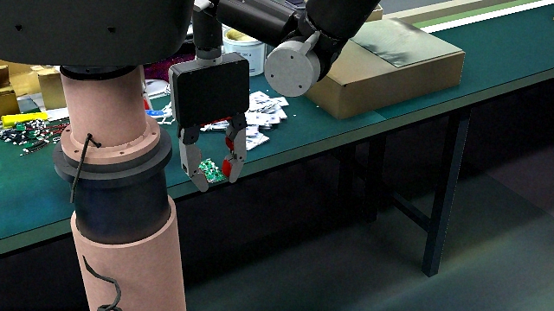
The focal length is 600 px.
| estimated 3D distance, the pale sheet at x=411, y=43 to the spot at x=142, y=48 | 1.1 meters |
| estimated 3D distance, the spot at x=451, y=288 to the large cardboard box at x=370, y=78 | 0.9 meters |
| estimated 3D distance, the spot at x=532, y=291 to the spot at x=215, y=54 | 1.4 meters |
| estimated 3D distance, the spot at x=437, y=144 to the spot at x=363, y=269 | 0.9 meters |
